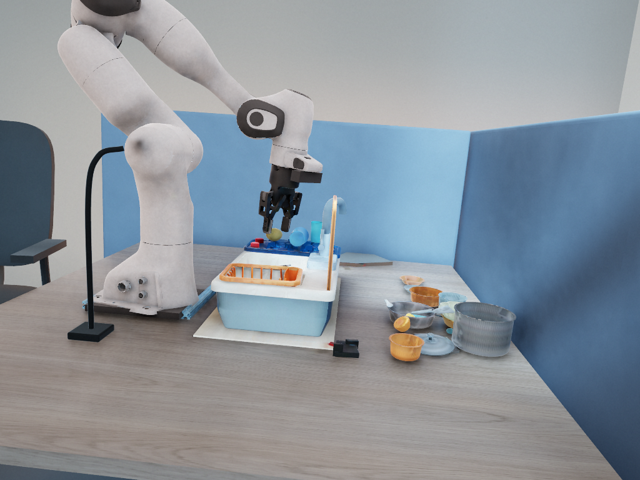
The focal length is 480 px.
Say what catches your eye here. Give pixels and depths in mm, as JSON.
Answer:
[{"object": "big pot", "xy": [486, 323], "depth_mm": 920}, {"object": "orange grid rack panel", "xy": [329, 272], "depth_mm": 915}, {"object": "orange drying rack", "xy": [291, 275], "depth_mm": 1036}, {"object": "orange round container", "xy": [409, 350], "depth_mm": 881}]

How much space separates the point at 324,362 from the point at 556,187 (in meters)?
0.539

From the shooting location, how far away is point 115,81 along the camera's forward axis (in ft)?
3.117

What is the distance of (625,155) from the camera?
678 millimetres

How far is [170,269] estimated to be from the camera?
3.344 ft

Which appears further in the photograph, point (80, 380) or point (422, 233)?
point (422, 233)

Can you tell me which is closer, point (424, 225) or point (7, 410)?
point (7, 410)

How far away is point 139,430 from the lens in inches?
24.81

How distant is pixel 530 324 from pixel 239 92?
858 mm

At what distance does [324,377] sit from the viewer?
807 millimetres

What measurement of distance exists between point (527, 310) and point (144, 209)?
81.7 cm

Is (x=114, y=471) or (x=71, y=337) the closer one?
(x=114, y=471)

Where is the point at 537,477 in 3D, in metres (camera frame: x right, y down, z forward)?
(0.267, 0.292, 0.594)

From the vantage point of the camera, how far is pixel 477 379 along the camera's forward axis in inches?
33.04

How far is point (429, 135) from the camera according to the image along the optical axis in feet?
5.296

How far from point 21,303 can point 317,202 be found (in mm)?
944

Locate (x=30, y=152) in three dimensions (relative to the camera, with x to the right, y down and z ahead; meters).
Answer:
(-1.116, -0.338, 1.856)

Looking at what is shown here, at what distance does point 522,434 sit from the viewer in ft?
2.244
